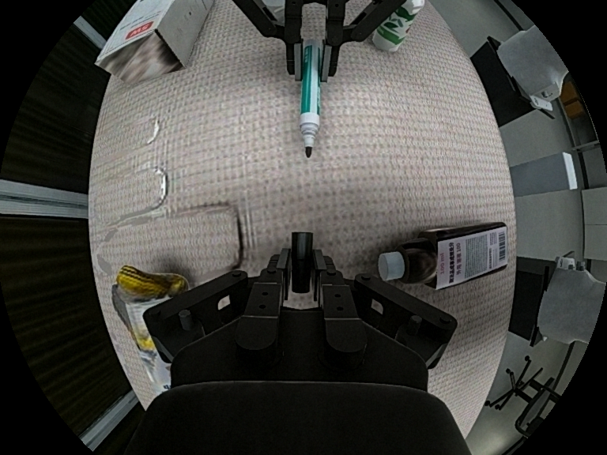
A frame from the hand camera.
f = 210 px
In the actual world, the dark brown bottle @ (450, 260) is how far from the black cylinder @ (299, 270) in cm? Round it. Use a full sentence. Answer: Going straight from the dark brown bottle @ (450, 260) to the black cylinder @ (299, 270) covers 13 cm.
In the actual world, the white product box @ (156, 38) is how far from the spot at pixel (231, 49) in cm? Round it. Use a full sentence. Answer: Going straight from the white product box @ (156, 38) to the spot at pixel (231, 49) covers 10 cm.
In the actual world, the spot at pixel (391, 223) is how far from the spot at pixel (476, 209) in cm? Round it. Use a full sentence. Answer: Going straight from the spot at pixel (391, 223) to the spot at pixel (476, 209) covers 12 cm.
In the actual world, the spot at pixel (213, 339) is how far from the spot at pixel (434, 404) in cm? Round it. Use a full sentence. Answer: Going straight from the spot at pixel (213, 339) to the spot at pixel (434, 404) covers 7 cm.
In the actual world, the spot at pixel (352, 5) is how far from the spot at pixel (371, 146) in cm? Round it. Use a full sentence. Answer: Going straight from the spot at pixel (352, 5) to the spot at pixel (371, 146) covers 27 cm.
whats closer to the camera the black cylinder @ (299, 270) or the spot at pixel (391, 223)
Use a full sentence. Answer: From the camera's viewpoint, the closer of the black cylinder @ (299, 270) and the spot at pixel (391, 223) is the black cylinder @ (299, 270).
